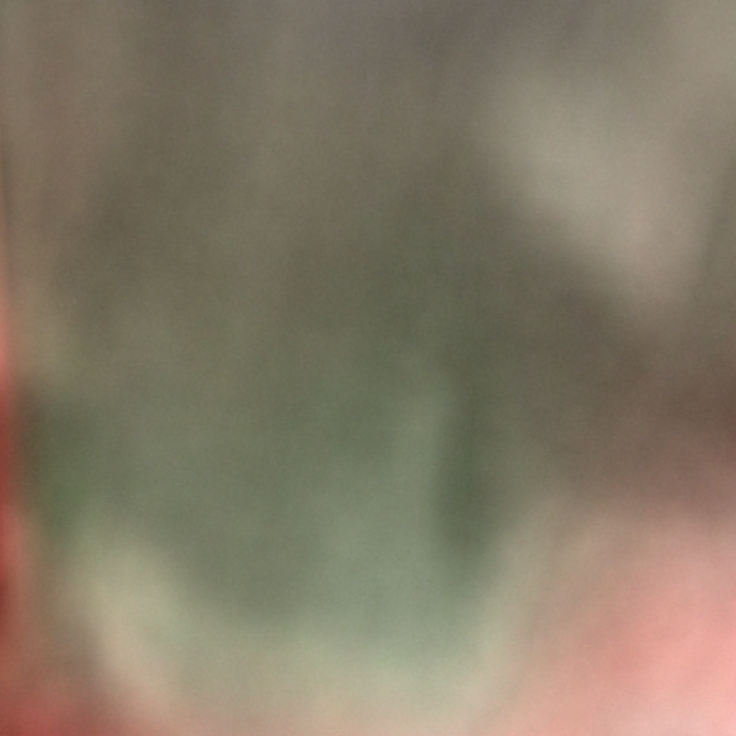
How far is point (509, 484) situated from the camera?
0.067 meters

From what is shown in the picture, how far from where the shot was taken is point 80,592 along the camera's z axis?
6.9 cm

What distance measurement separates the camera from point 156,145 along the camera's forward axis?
0.060 metres

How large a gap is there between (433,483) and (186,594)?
2.1cm

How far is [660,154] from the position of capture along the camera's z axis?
61mm

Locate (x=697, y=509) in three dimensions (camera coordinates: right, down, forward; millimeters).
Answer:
(24, 10, 67)

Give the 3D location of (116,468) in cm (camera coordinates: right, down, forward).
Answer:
(-1.8, 0.7, 6.6)

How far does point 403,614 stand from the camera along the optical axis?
6.9 cm

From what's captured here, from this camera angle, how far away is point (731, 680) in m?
0.070

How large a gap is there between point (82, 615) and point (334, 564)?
0.066 ft

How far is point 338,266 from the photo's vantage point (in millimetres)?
61

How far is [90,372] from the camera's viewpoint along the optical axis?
6.4 cm

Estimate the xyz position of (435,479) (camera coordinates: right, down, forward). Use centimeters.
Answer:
(0.5, 0.8, 6.5)

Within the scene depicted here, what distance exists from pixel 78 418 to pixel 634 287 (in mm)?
40

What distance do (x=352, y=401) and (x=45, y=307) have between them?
23 millimetres

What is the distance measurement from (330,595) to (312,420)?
0.014 meters

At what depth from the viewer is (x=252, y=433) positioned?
65 mm

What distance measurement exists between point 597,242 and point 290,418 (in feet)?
0.079
